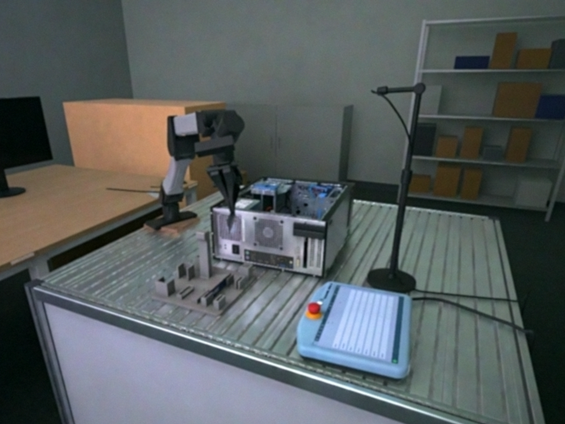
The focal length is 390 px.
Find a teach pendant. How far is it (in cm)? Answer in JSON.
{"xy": [373, 343], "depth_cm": 79.1}
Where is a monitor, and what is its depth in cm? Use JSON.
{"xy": [11, 123], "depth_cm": 205.2}
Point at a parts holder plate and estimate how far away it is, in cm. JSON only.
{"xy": [188, 290], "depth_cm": 104.0}
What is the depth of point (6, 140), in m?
2.046
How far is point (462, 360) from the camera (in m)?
0.809
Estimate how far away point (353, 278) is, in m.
1.133
